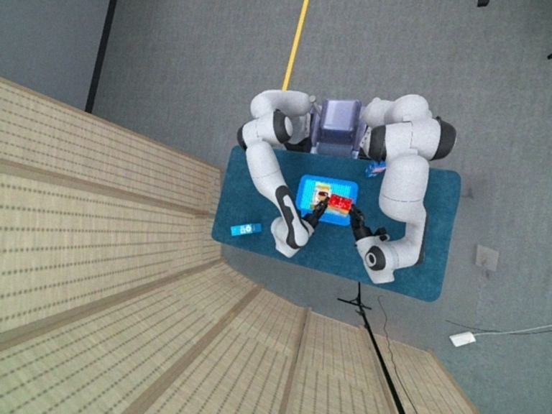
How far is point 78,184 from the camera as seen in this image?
94.7 cm

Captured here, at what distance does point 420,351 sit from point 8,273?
2528 millimetres

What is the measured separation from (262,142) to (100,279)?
43.59 inches

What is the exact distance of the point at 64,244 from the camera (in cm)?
88.1

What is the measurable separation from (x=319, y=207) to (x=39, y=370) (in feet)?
3.860

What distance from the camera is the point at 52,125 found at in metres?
0.866

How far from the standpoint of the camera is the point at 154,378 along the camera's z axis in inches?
31.60

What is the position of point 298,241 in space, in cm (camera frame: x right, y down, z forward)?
(8.4, 12.6, 71.6)

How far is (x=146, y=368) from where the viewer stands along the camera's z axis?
0.824m

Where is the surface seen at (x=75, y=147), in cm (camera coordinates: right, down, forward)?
(-97.6, -28.9, 94.2)

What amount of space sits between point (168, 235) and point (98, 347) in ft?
2.453

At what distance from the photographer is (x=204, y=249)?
1858 millimetres

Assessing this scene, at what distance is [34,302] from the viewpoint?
2.546ft

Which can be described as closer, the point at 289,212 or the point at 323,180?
the point at 289,212

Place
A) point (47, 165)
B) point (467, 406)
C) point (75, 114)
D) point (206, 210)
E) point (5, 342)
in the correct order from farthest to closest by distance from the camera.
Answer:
point (206, 210) → point (467, 406) → point (75, 114) → point (47, 165) → point (5, 342)

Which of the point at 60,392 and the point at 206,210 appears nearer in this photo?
the point at 60,392

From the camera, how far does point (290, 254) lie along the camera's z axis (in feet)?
2.719
